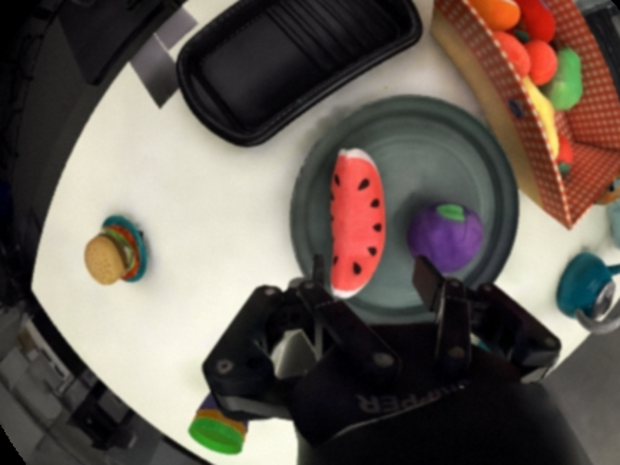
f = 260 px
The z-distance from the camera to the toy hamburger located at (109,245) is 9.7 in.
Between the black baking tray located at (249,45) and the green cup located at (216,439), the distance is 20.3 in.
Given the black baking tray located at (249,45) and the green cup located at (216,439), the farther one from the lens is the green cup.
